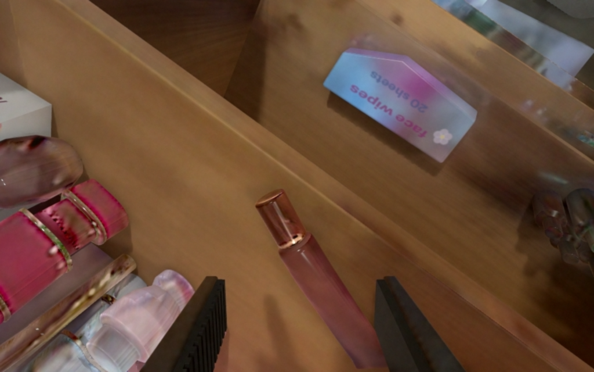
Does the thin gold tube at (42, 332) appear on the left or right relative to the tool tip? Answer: left
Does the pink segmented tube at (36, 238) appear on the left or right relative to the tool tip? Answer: left
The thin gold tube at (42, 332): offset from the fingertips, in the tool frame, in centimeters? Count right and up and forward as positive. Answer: [-15.1, -5.6, 5.9]
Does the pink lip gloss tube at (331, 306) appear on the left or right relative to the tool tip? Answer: right
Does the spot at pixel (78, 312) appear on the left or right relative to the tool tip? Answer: left
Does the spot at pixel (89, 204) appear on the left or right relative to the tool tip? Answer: left
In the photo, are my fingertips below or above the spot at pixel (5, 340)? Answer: above
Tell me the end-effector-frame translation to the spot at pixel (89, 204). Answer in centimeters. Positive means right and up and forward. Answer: [-13.1, 1.3, 8.7]
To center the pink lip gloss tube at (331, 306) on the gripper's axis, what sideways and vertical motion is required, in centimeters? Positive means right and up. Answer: [1.6, -2.4]
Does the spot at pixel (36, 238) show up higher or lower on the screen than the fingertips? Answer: higher
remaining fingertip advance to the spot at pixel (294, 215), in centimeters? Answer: 3.1
